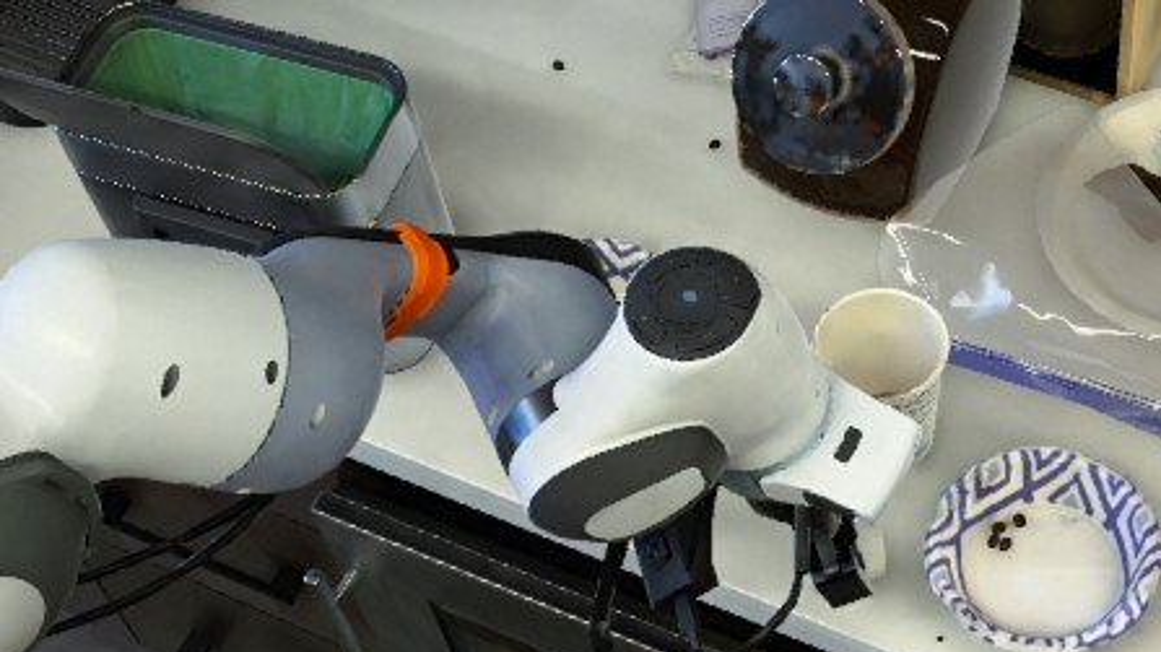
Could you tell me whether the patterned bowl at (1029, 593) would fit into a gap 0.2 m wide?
yep
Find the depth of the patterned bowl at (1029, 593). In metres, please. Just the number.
1.55
